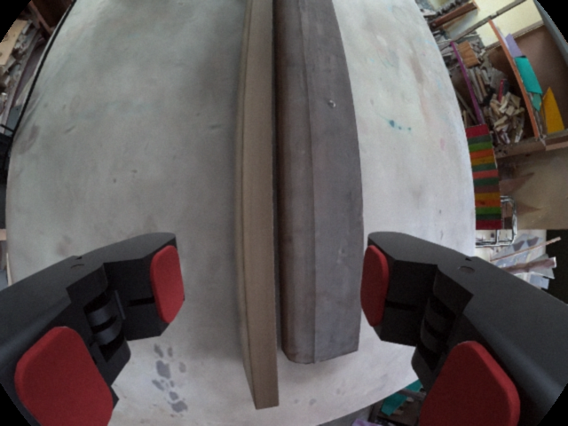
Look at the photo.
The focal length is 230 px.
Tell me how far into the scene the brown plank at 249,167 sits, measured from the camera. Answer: 18.3 cm
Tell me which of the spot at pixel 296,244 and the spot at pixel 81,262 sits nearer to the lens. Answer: the spot at pixel 81,262
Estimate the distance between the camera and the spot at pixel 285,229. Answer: 26.2 cm
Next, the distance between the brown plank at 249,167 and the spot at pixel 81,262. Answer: 14.4 cm
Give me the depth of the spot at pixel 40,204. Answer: 18.8 cm
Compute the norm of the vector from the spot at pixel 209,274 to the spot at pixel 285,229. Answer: 10.8 cm
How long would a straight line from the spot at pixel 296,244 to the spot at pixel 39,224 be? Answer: 36.5 cm
